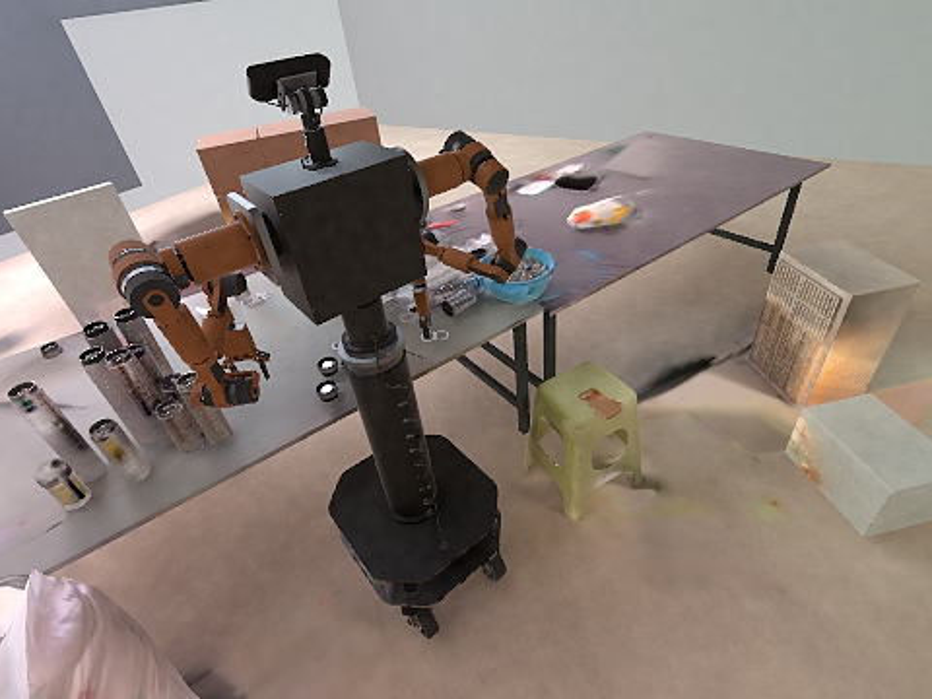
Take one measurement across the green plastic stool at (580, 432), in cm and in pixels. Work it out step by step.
True size ≈ 44.1 cm
Edges: (549, 380), (609, 480)
Apparent size = √((609 − 549)² + (480 − 380)²) = 117 px
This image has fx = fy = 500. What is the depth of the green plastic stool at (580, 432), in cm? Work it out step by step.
Distance from the camera = focal length × true size ÷ apparent size = 500 × 44.1 ÷ 117 = 188.5 cm
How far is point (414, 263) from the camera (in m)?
1.099
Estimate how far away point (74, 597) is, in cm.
111.3
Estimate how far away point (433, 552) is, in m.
1.454
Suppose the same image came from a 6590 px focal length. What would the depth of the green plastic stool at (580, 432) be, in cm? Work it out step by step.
Distance from the camera = focal length × true size ÷ apparent size = 6590 × 44.1 ÷ 117 = 2483.9 cm
